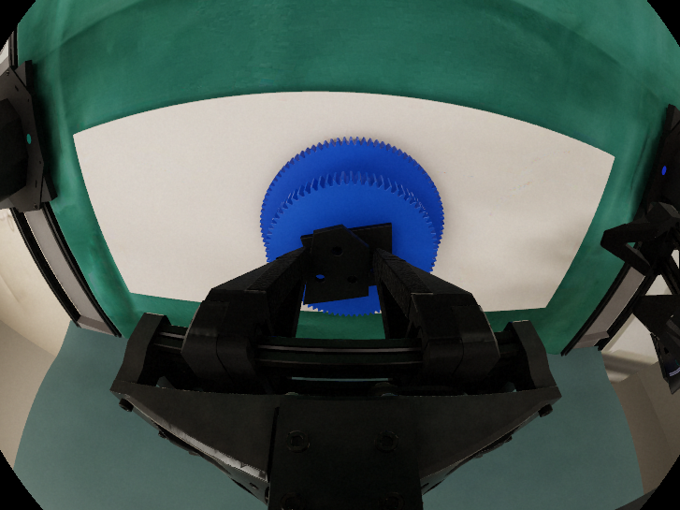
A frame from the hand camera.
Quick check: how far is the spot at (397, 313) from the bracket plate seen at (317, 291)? 5.6 cm
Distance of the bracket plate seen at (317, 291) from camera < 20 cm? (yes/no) Yes
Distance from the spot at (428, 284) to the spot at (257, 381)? 7.2 cm
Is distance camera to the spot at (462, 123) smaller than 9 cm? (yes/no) No
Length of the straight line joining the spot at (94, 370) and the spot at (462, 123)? 64.7 cm
